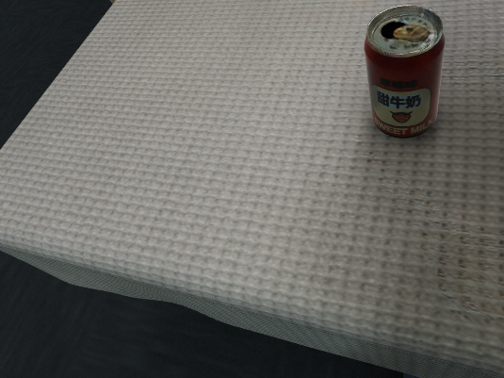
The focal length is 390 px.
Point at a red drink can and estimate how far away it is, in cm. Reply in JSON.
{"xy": [403, 82], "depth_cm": 25.4}
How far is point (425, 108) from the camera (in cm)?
27.9
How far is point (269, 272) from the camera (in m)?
0.269
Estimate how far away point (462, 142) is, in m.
0.293
